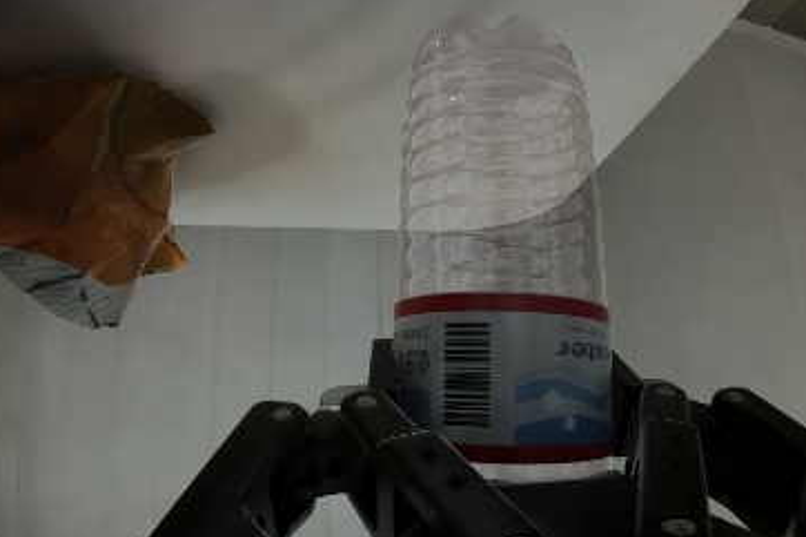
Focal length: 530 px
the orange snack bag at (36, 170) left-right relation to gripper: left
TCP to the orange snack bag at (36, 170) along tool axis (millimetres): 30
